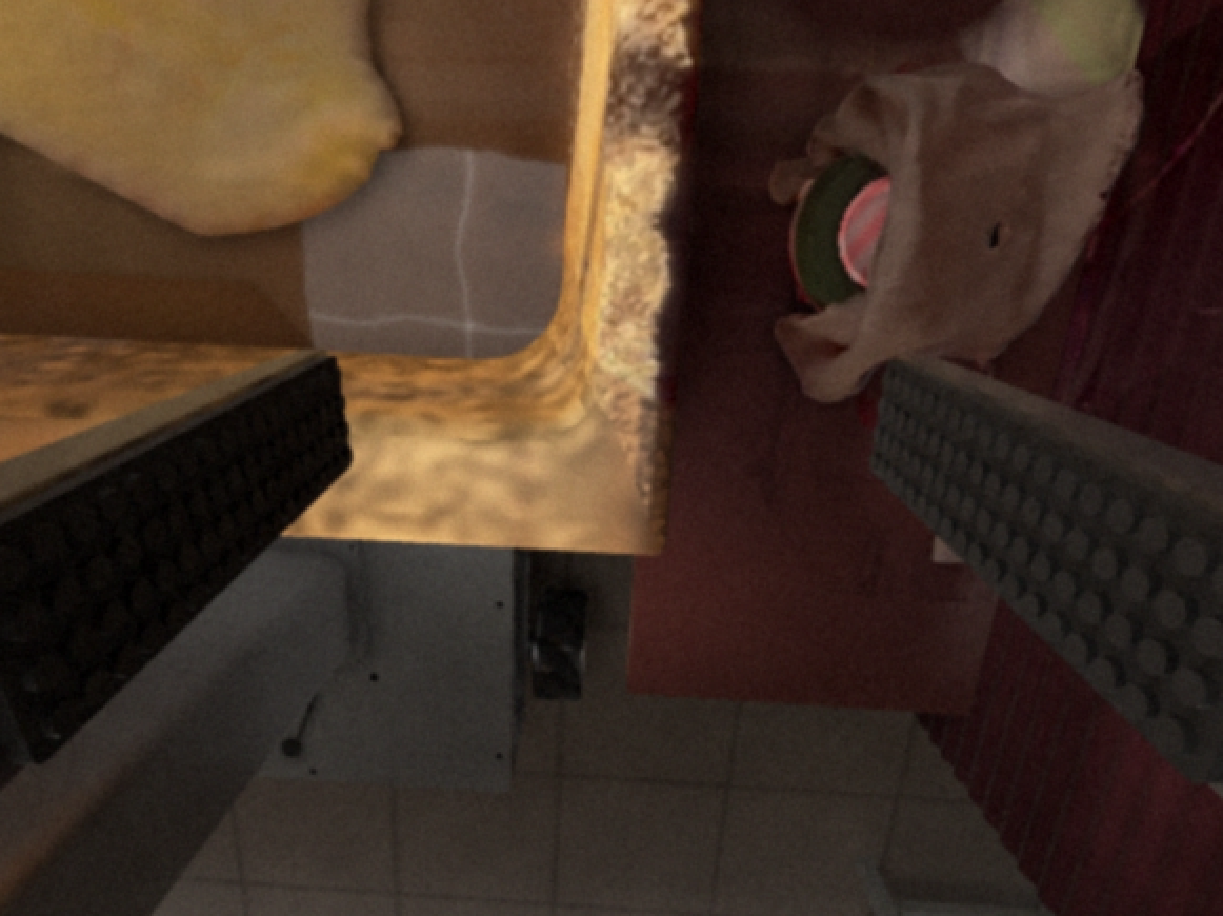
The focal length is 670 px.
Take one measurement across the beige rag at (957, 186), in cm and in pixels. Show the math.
Actual size ≈ 14.6 cm
Endpoints: (954, 63), (963, 357)
Size in the image = √((963 - 954)² + (357 - 63)²) = 294 px
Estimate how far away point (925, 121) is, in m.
0.274
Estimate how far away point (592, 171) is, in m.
0.244
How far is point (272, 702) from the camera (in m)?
0.657
